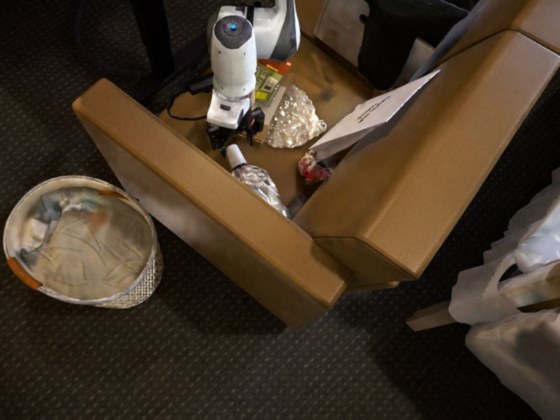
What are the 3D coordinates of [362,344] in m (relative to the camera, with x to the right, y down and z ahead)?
(0.275, 0.450, 1.526)

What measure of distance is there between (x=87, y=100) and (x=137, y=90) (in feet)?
2.290

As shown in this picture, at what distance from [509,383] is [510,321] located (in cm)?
22.9

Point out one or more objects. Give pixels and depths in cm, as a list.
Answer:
- clear wrapper [300, 116]: 124.8 cm
- laundry basket [55, 257]: 125.3 cm

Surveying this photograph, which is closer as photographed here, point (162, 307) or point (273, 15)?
point (273, 15)

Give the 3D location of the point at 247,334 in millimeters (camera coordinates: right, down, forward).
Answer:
(-107, 411, 1507)

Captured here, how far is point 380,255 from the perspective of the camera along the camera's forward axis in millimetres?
763

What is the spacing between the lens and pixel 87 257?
1.274 m

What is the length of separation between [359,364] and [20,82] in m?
1.628

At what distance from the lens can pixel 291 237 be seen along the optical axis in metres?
0.907

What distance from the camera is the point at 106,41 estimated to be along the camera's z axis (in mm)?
1841

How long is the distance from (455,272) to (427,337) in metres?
0.259

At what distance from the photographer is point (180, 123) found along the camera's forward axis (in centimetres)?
123.9

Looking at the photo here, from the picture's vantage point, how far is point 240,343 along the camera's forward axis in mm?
1495

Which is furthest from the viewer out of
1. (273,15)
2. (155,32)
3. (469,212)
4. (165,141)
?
(469,212)

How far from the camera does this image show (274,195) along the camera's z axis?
1.138 m

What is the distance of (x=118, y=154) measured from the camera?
1032 millimetres

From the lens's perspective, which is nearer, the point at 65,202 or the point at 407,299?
the point at 65,202
